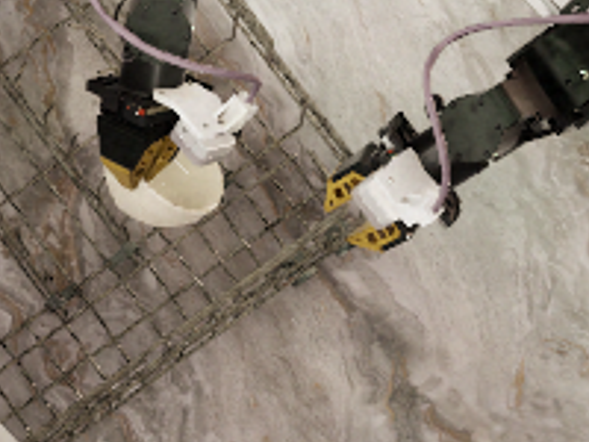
[request] How far is point <72, 425> from where the picture was taken?
[reply] Approximately 3.50 metres.
[request] What is the distance between the camera and point <27, 375>?
[reply] Approximately 3.62 metres.
[request] How much further away from here is point <566, 281> than point <455, 139>?
[reply] Approximately 0.48 metres.
[request] Need depth of point <145, 193> from the camera.
[reply] Approximately 3.40 metres.
[request] Estimate the distance from the camera to point <151, 7>.
[reply] Approximately 3.24 metres.
[request] Distance of point <502, 201> from the lens?
[reply] Approximately 3.71 metres.
